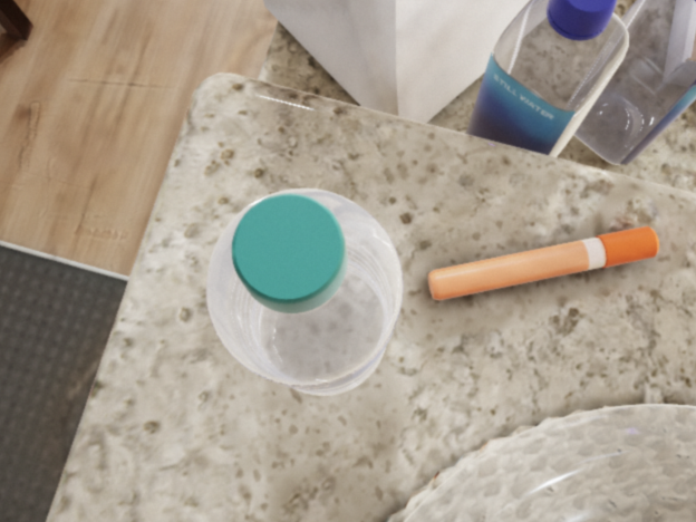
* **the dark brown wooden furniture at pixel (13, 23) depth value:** 1436 mm
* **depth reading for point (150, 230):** 404 mm
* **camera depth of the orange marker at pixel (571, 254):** 380 mm
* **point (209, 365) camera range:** 388 mm
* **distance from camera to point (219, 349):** 390 mm
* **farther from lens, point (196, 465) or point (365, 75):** Point (365, 75)
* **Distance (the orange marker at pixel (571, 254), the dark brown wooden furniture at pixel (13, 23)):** 1368 mm
